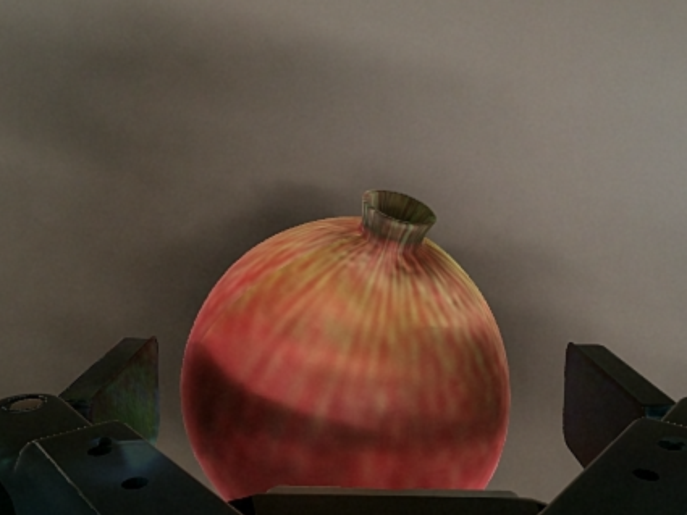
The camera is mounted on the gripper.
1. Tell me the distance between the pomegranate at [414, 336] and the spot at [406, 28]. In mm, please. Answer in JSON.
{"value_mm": 95}
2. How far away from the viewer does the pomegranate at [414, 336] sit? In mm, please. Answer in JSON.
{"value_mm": 130}
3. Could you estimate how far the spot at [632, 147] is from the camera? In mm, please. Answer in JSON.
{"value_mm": 187}
